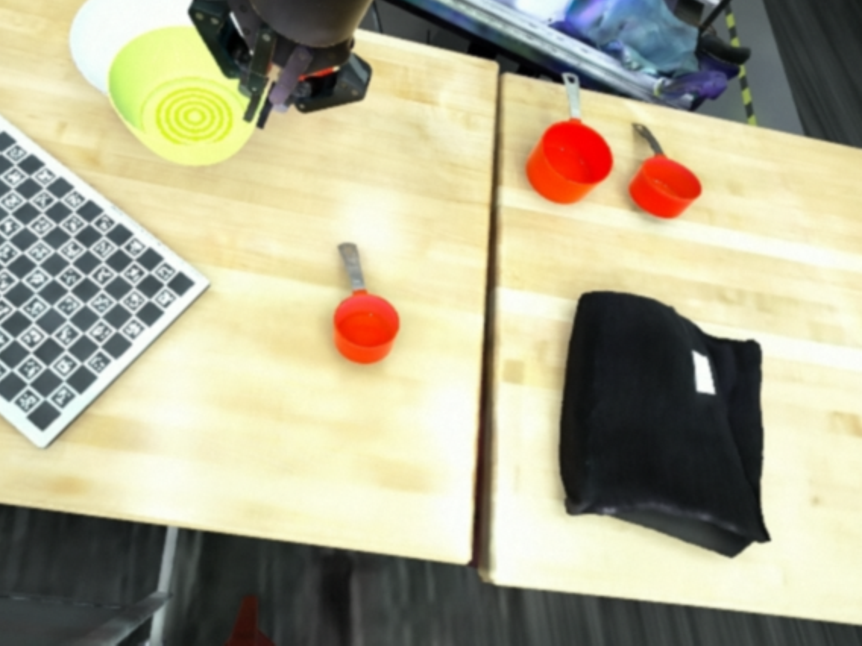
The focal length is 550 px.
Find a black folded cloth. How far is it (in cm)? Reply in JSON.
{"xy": [677, 398], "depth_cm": 52.7}
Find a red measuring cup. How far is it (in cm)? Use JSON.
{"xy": [676, 184], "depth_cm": 67.9}
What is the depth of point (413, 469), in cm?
51.1
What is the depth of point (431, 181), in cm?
63.6
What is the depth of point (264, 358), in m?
0.526
